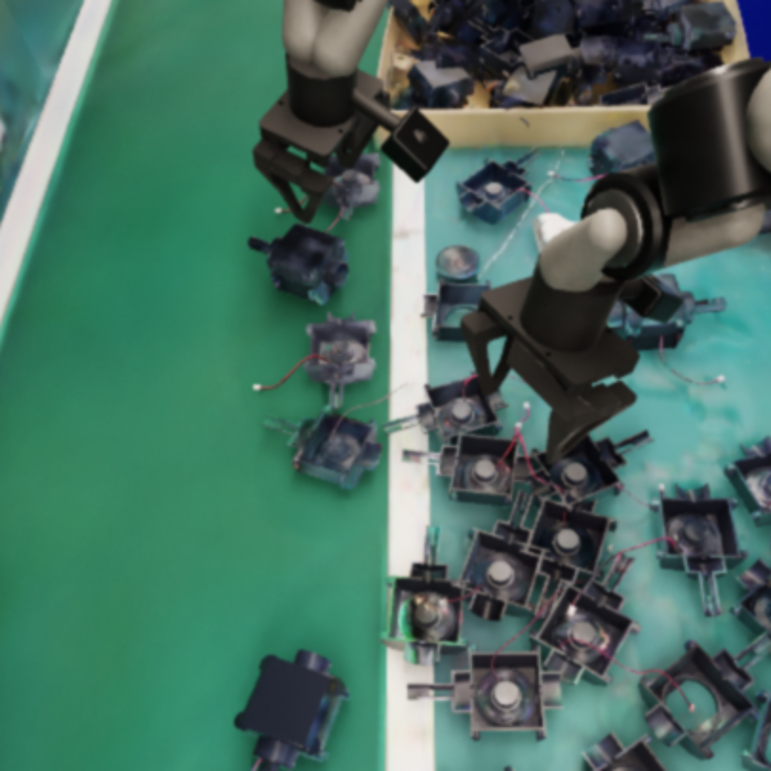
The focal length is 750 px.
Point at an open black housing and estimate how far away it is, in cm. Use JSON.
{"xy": [469, 459], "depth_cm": 70.2}
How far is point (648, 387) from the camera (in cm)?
73.8
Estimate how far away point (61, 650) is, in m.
0.649
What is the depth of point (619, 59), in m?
0.938
